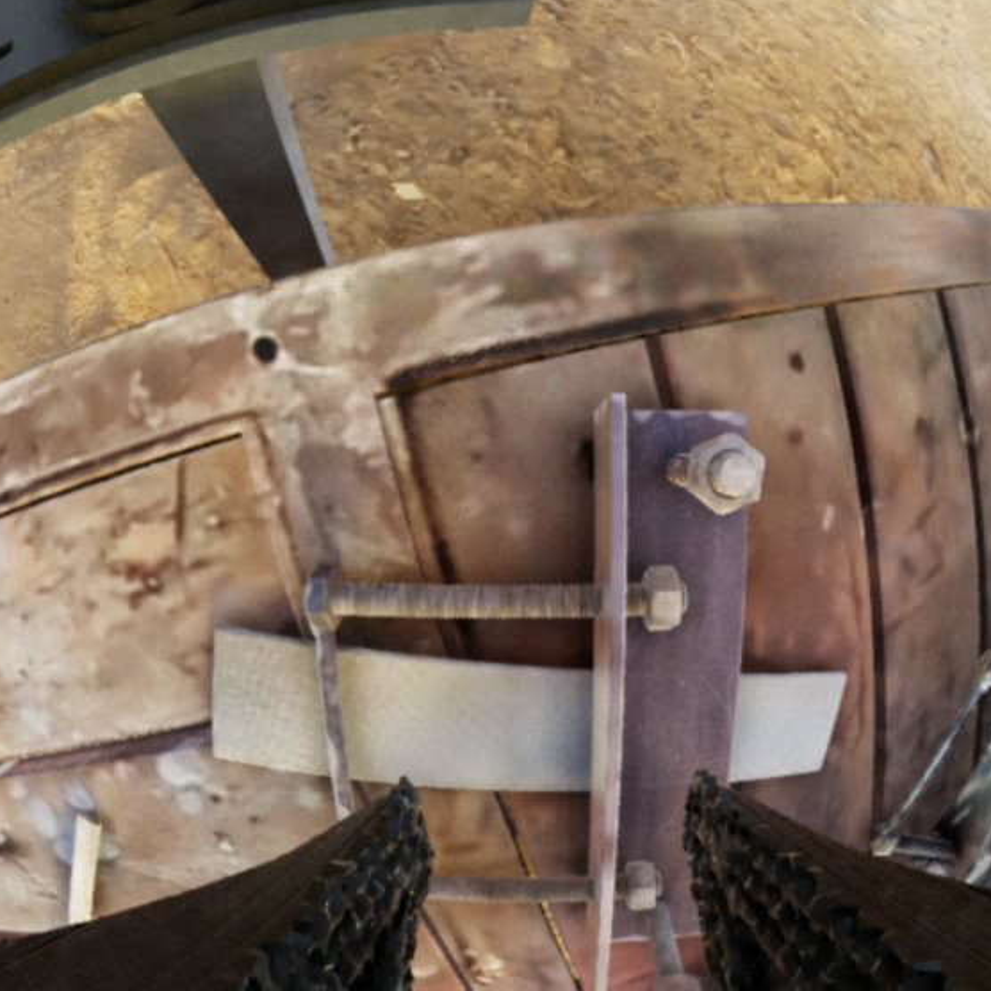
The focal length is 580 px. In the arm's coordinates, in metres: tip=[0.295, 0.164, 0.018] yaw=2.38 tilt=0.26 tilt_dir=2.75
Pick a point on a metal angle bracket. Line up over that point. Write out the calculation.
Metal angle bracket: pixel (690, 633)
Going straight down, the gripper lands at: (494, 681)
Error right in the picture ≈ 0.049 m
Error up in the picture ≈ 0.011 m
Picture right, in the arm's axes = (cos(yaw), sin(yaw)) = (cos(2.38), sin(2.38)) = (-0.724, 0.690)
Picture up, in the arm's axes = (-sin(yaw), cos(yaw)) = (-0.690, -0.724)
Move = error right * picture right + error up * picture up = 0.049 * (-0.724, 0.690) + 0.011 * (-0.690, -0.724) = (-0.043, 0.026) m
New position = tip + move = (0.295, 0.164) + (-0.043, 0.026) = (0.252, 0.190) m
Distance to move = sqrt((-0.043)^2 + 0.026^2) = 0.050 m
Lined up before the move (within 0.02 m)? 0.050 >= 0.02, so no
